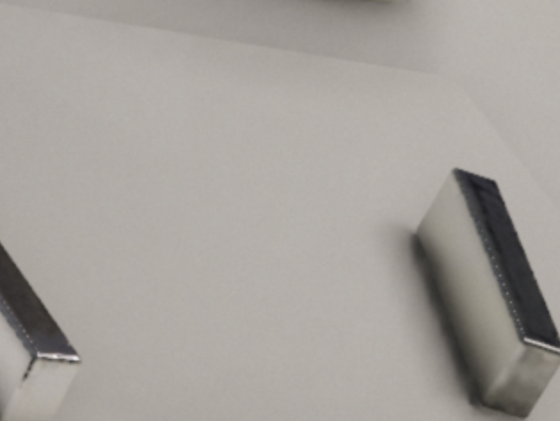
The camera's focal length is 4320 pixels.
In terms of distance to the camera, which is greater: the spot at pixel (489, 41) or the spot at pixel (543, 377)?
spot at pixel (489, 41)

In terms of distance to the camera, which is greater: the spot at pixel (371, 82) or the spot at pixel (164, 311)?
spot at pixel (371, 82)

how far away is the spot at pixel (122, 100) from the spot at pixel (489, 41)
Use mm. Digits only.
145

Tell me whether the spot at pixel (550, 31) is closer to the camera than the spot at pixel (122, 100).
No.

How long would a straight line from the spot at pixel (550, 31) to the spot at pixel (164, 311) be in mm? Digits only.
229

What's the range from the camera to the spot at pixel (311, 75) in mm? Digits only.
901

